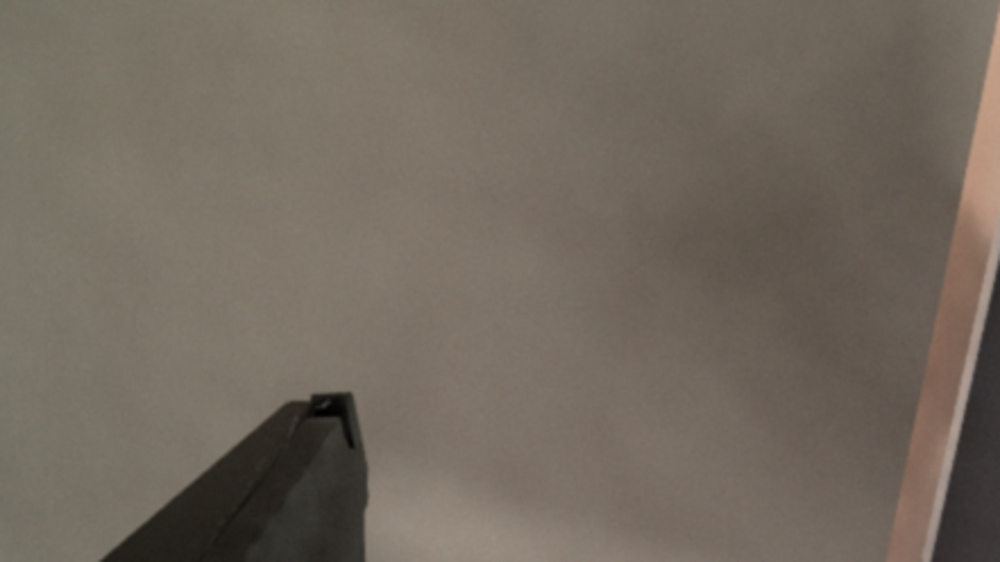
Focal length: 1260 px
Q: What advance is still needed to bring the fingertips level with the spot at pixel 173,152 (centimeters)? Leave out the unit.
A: 5.1
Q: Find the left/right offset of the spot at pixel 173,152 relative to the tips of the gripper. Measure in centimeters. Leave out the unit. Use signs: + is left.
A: 5.8
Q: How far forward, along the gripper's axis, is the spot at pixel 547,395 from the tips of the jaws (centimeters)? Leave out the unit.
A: 2.8
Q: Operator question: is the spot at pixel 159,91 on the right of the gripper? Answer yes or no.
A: no
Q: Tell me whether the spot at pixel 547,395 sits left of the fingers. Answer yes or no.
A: yes
